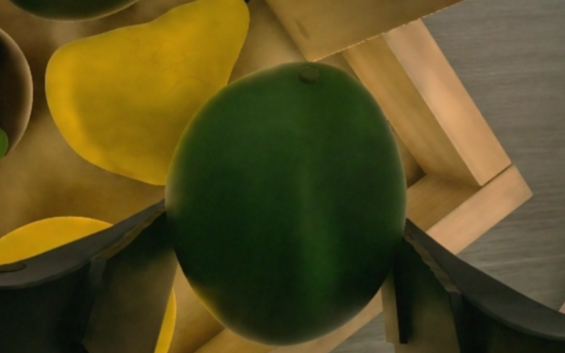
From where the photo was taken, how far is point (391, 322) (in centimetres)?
12.8

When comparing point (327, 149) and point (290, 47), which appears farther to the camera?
point (290, 47)

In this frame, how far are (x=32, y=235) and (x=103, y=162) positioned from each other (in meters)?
0.038

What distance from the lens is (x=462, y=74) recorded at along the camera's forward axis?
9.33 inches

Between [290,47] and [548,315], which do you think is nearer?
[548,315]

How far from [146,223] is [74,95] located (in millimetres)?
66

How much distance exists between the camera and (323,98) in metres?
0.101

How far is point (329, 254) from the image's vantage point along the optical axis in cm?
10.2

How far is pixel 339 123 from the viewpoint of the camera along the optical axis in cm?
10.1

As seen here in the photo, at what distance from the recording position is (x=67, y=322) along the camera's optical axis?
0.084 meters

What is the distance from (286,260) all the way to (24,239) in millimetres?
107

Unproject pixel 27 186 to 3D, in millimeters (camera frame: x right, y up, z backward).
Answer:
(-115, -5, -208)

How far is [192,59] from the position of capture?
0.554 feet

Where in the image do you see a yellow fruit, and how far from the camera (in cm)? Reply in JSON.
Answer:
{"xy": [113, 118], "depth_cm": 15.7}

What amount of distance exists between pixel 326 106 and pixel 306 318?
5.3cm

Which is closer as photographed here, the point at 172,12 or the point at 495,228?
the point at 172,12

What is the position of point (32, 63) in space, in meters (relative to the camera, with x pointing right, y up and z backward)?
(-0.110, 0.049, -0.203)

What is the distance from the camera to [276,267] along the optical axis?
0.102 m
